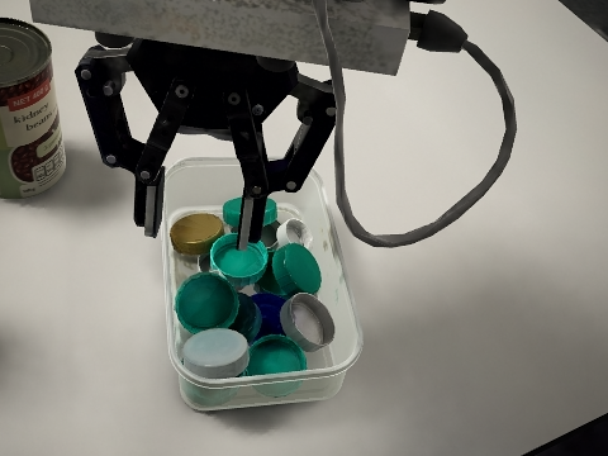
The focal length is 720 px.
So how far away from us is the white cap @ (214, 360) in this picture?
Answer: 416 mm.
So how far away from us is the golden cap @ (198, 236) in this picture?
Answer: 508 mm.
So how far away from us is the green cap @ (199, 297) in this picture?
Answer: 457 mm.
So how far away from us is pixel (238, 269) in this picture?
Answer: 504 mm.
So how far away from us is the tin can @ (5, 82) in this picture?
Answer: 454 mm.
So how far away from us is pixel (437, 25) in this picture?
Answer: 257 mm.
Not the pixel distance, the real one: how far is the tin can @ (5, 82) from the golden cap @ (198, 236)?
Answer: 162 mm.
